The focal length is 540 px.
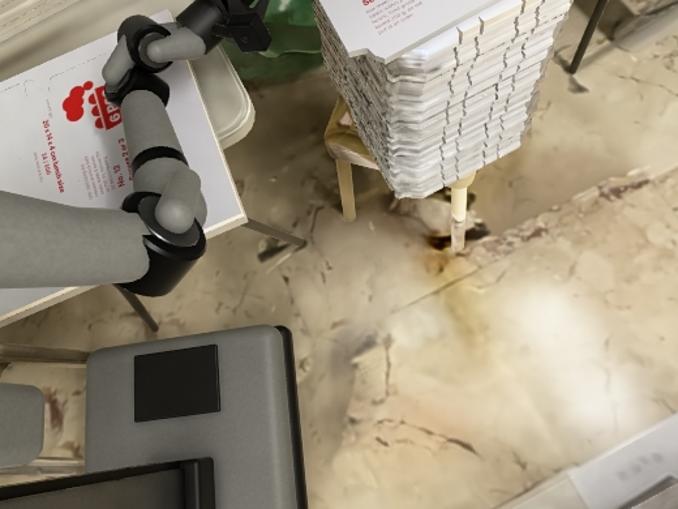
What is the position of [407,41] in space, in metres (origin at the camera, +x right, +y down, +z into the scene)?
(0.082, -0.255, 0.652)

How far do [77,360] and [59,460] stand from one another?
0.25 metres

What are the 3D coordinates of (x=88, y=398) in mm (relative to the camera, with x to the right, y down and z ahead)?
(-576, 332, 1227)

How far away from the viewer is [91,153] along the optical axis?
774mm

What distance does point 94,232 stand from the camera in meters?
0.44

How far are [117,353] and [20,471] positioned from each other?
320 mm

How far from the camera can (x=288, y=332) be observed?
1.30m

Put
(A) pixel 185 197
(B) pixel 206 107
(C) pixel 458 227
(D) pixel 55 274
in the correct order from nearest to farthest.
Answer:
1. (D) pixel 55 274
2. (A) pixel 185 197
3. (B) pixel 206 107
4. (C) pixel 458 227

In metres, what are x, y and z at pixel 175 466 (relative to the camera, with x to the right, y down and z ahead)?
(-0.320, 0.415, 1.038)

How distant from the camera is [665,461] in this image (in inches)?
45.93

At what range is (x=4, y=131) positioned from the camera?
80.9 cm

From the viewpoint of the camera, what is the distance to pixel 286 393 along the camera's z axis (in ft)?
3.94

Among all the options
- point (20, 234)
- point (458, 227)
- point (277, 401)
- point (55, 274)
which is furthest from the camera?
point (458, 227)

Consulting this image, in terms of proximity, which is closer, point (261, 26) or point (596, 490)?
point (261, 26)

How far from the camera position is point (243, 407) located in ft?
3.81

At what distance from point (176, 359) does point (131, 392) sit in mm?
128

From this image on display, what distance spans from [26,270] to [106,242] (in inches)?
2.55

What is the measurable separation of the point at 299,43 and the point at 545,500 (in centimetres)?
134.0

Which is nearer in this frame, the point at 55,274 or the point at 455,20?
the point at 55,274

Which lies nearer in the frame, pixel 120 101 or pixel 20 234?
pixel 20 234

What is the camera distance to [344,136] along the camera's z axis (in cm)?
108.1

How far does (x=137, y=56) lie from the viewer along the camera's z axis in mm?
665

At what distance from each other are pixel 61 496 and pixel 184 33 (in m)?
0.62
